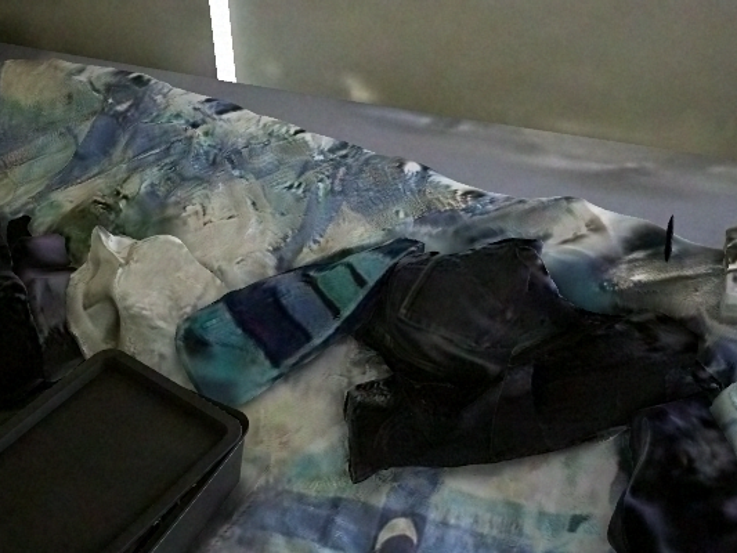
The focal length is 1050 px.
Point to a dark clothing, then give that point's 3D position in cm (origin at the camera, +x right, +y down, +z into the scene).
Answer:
[441,361], at (10.0, 11.7, 144.2)

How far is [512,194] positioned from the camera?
72.98 inches

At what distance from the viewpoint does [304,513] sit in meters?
1.32

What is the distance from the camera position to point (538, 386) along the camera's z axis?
1350mm

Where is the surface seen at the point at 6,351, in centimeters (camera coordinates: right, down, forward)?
(-48.2, 10.0, 139.4)

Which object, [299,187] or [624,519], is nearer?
[624,519]

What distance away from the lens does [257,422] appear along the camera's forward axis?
1441mm

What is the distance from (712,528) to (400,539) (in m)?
0.38

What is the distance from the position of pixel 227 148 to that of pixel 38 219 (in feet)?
1.11

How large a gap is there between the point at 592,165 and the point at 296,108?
581mm

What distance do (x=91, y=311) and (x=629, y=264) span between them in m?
0.78

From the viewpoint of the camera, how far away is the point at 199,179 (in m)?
1.78

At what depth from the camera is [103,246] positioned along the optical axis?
1568 mm

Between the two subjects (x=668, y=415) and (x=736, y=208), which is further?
(x=736, y=208)

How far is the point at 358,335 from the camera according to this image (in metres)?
1.56

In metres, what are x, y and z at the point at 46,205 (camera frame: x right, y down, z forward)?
(-0.543, -0.120, 1.768)

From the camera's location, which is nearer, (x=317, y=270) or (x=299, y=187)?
(x=317, y=270)

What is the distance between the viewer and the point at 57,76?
1.95 m
